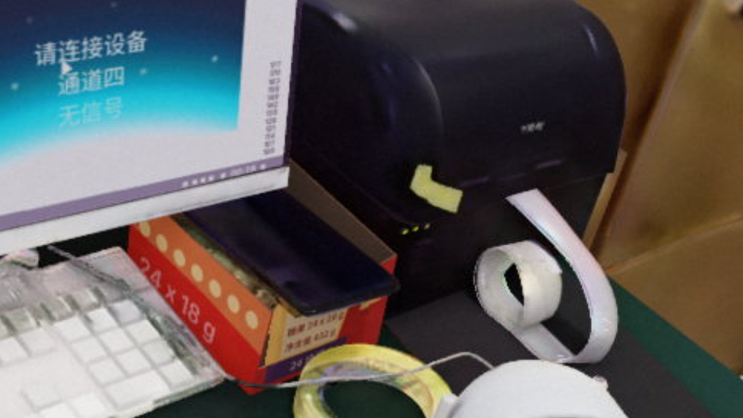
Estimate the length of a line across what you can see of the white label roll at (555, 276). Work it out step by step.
Real size: about 8.9 cm
Edges: (500, 322), (588, 250)
Size in the image = sqrt((588 - 500)^2 + (322 - 250)^2) = 114 px
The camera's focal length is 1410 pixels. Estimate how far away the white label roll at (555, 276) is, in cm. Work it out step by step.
Depth = focal length * real size / size in the image = 1410 * 8.9 / 114 = 110.1 cm
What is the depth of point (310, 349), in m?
0.96
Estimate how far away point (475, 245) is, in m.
1.07
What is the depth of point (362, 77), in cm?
98.1
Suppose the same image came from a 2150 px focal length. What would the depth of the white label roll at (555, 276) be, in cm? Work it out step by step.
Depth = focal length * real size / size in the image = 2150 * 8.9 / 114 = 167.9 cm
